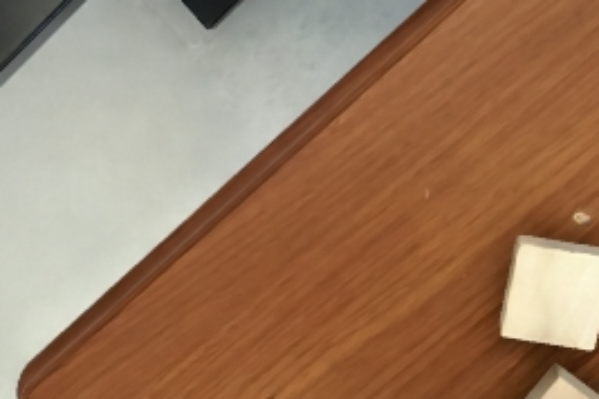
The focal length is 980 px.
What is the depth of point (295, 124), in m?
0.307
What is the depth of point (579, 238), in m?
0.305
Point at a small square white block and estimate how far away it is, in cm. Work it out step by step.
Pixel: (537, 292)
Edges: (548, 342), (564, 242)
Span in pixels = sqrt((564 - 548)^2 + (342 - 242)^2) = 101 px
True span: about 3.1 cm
Distance = focal length * true span / span in pixels = 980 * 3.1 / 101 = 30.1 cm
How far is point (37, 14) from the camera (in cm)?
33.4
